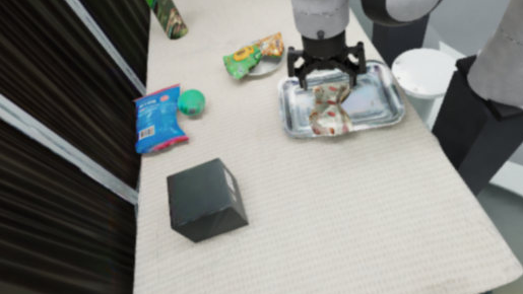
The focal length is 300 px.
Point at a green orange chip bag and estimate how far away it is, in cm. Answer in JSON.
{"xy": [236, 61], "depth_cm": 78.0}
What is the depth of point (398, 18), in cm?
34.8
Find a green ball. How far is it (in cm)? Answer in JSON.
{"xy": [194, 106], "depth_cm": 71.8}
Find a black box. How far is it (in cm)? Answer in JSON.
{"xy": [199, 191], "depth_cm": 52.2}
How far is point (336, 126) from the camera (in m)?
0.617
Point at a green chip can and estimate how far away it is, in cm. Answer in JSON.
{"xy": [164, 3], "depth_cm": 87.8}
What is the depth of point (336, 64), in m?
0.542
